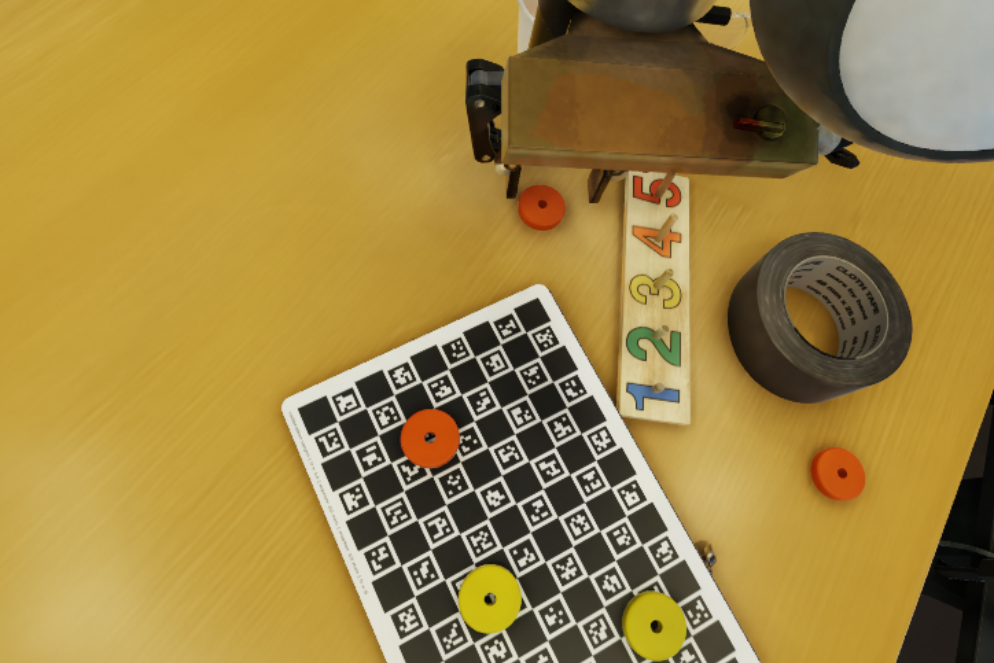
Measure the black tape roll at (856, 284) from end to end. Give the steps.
Real size: about 12.6 cm
Opposite edges: (733, 346), (898, 286)
Size in the image = sqrt((898 - 733)^2 + (346 - 286)^2) = 176 px
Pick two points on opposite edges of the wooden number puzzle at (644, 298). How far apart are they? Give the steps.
Real size: about 5.4 cm
Opposite edges: (620, 298), (688, 298)
Size in the image = 688 - 620 = 68 px
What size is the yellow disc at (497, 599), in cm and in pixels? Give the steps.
Real size: about 3.8 cm
Opposite edges: (458, 599), (521, 599)
Size in the image = 521 - 458 = 63 px
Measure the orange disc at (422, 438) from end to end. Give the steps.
Real size: about 3.8 cm
Opposite edges: (400, 438), (459, 438)
Size in the image = 459 - 400 = 59 px
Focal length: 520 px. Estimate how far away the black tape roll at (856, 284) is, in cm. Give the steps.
Depth = focal length * real size / size in the image = 520 * 12.6 / 176 = 37.2 cm
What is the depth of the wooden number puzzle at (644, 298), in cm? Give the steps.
Depth = focal length * real size / size in the image = 520 * 5.4 / 68 = 41.3 cm
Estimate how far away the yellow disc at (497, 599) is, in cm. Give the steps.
Depth = focal length * real size / size in the image = 520 * 3.8 / 63 = 31.4 cm
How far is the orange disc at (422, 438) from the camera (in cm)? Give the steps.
Depth = focal length * real size / size in the image = 520 * 3.8 / 59 = 33.5 cm
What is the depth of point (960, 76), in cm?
10.5
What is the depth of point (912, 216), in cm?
47.0
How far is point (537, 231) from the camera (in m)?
0.415
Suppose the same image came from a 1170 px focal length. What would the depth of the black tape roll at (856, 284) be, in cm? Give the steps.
Depth = focal length * real size / size in the image = 1170 * 12.6 / 176 = 83.8 cm
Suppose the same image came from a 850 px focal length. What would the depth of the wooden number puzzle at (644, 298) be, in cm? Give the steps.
Depth = focal length * real size / size in the image = 850 * 5.4 / 68 = 67.5 cm
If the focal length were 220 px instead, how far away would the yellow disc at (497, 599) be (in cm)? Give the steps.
Depth = focal length * real size / size in the image = 220 * 3.8 / 63 = 13.3 cm
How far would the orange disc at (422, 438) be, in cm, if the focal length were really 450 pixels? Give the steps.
Depth = focal length * real size / size in the image = 450 * 3.8 / 59 = 29.0 cm
